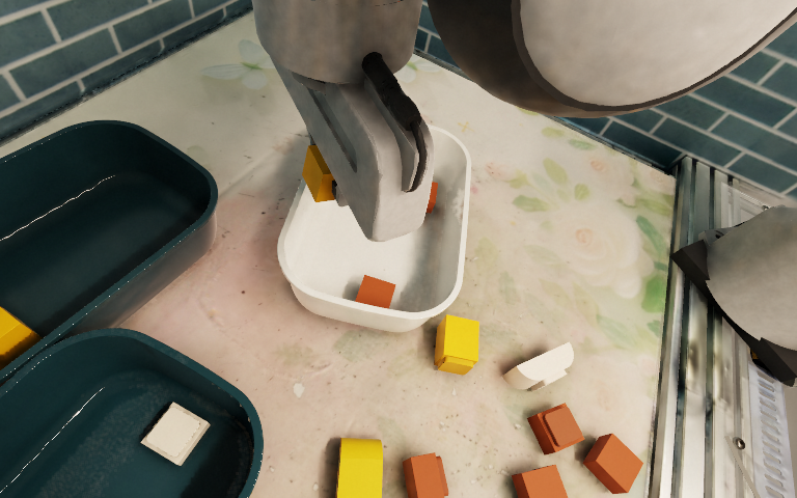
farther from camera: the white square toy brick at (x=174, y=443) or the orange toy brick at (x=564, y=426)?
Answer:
orange toy brick
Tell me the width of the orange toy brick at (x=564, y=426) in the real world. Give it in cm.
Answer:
3.6
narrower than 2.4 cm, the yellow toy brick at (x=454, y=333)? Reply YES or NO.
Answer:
NO.
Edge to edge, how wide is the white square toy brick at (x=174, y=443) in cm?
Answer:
3.3
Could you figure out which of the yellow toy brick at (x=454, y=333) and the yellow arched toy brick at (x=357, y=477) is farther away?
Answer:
yellow toy brick
